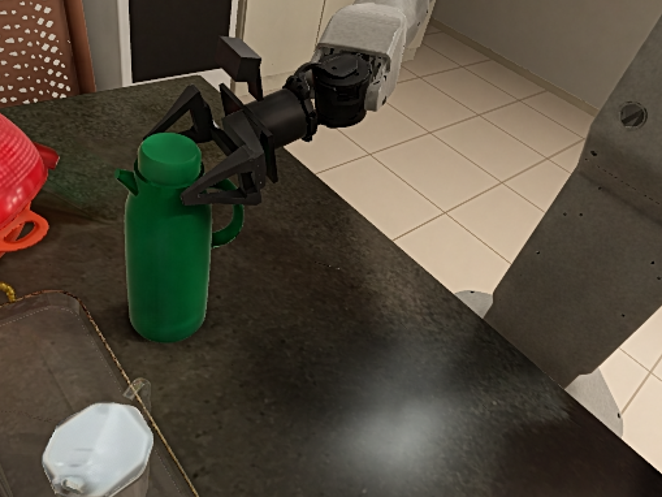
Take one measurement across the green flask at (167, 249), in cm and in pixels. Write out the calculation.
Real size ≈ 11.5 cm
Edges: (125, 254), (228, 243)
Apparent size = √((228 - 125)² + (254 - 243)²) = 104 px
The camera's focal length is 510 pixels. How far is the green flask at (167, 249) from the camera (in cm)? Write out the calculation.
Depth = focal length × real size / apparent size = 510 × 11.5 / 104 = 56.4 cm
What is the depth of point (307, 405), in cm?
61.9
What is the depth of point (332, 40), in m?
0.60
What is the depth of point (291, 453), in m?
0.57
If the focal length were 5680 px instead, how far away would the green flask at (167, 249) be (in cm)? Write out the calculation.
Depth = focal length × real size / apparent size = 5680 × 11.5 / 104 = 628.1 cm
